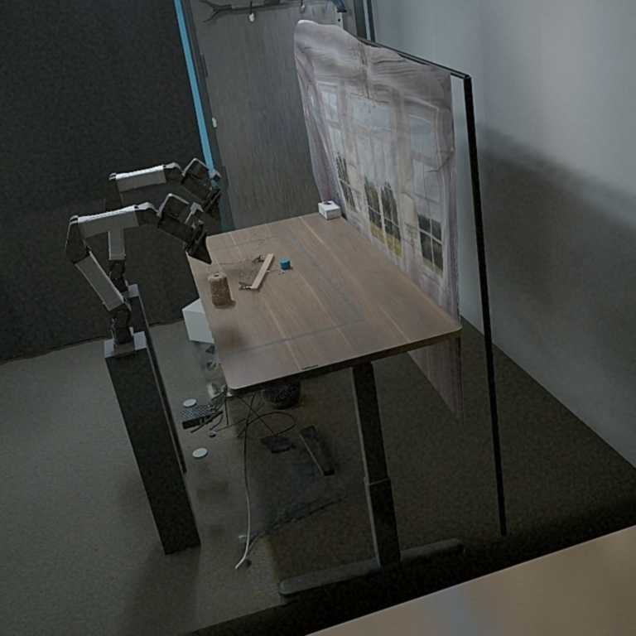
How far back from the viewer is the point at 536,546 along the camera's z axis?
262.7cm

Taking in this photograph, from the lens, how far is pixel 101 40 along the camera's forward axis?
410.3cm

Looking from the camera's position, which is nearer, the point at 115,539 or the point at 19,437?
the point at 115,539

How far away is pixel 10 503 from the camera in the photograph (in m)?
3.328

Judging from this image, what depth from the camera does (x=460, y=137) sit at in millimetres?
3743

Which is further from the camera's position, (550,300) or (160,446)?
(550,300)

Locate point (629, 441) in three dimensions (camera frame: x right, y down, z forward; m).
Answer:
(1.209, 0.480, 2.916)

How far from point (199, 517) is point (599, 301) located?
1793 mm

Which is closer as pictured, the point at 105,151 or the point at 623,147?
the point at 623,147

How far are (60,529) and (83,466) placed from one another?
43.7 centimetres

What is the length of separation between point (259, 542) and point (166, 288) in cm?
226.2

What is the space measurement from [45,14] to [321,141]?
5.741 feet

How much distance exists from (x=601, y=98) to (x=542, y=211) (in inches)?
25.66

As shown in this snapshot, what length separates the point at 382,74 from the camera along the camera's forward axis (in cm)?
247.9

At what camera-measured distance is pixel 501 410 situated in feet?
11.188

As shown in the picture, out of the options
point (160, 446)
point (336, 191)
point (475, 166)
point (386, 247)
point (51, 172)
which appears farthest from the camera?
point (51, 172)

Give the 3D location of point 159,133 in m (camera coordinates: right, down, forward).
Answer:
(-0.925, -1.075, 4.388)

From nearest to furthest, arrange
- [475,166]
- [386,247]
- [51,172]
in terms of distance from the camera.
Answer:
[475,166] → [386,247] → [51,172]

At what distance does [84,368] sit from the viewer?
444.0 centimetres

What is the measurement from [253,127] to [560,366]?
2.343 metres

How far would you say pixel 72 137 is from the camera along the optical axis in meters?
4.275

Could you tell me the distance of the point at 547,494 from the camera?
2.858m

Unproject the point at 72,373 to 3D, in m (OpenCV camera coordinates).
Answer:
(-1.438, 0.327, 4.405)
